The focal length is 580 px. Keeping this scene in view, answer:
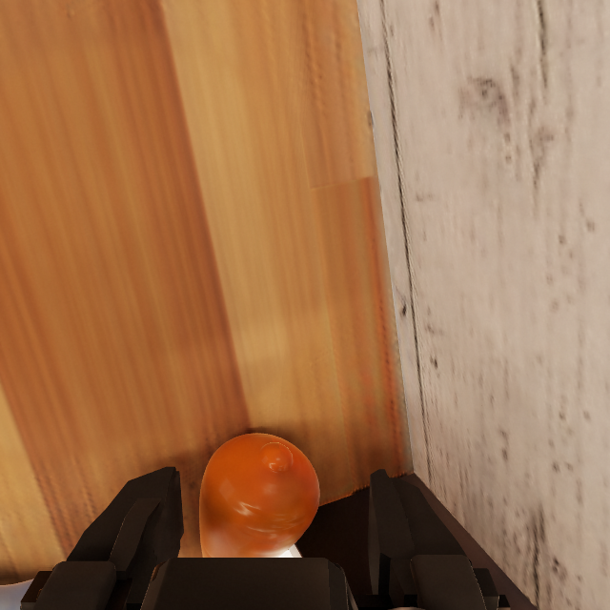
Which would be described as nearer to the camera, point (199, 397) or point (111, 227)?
point (111, 227)

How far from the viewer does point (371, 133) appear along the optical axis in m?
0.158

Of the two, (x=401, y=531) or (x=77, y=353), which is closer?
(x=401, y=531)

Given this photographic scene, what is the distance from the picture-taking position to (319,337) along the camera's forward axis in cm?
17.0

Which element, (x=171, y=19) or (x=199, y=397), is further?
(x=199, y=397)

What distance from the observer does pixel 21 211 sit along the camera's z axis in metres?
0.135

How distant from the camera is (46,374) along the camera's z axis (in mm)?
148

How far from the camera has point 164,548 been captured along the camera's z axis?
0.136 meters

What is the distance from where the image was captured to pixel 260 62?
14.3cm

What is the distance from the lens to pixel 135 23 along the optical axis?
0.433 ft

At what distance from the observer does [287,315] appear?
16.5cm

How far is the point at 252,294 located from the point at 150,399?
4.0cm

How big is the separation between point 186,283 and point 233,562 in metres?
0.084

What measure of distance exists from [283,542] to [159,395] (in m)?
0.051

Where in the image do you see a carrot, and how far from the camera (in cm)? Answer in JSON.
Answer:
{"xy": [247, 511], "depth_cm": 14.3}

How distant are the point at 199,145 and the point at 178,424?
0.253ft

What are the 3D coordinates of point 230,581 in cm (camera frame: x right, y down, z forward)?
(-1.0, 3.9, 8.0)

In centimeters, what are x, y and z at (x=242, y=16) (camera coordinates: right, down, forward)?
(-1.5, -6.9, 13.9)
